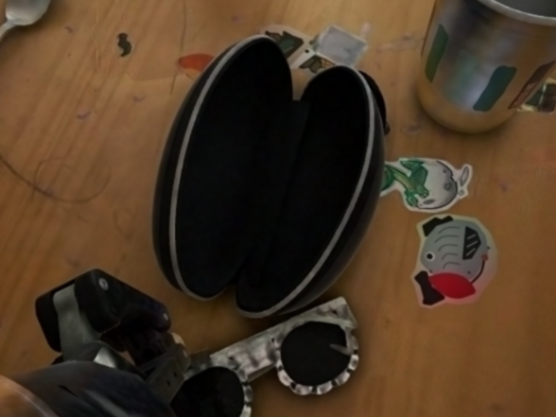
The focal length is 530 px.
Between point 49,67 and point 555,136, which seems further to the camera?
point 49,67

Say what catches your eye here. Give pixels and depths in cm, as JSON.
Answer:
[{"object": "silver spoon", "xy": [37, 2], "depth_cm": 39.3}, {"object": "black case", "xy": [275, 232], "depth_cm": 31.9}]

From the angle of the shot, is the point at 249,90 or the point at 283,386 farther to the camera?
the point at 249,90

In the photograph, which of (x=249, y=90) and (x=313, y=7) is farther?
(x=313, y=7)

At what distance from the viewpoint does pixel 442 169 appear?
33.8 centimetres

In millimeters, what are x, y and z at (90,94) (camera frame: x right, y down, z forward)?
(-130, -79, 366)

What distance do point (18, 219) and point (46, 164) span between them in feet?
0.133

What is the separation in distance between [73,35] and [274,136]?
173mm

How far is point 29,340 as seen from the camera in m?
0.304

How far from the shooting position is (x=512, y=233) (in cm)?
32.1

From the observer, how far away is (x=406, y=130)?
1.147ft

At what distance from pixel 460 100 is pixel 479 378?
0.158 m

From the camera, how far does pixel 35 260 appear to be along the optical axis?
12.68 inches

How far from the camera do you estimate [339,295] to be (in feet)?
1.016

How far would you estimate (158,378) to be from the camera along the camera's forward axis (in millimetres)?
199

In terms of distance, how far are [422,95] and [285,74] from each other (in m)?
0.090

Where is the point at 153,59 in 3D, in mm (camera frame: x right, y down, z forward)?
(-88, -106, 376)

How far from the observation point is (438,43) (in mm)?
294
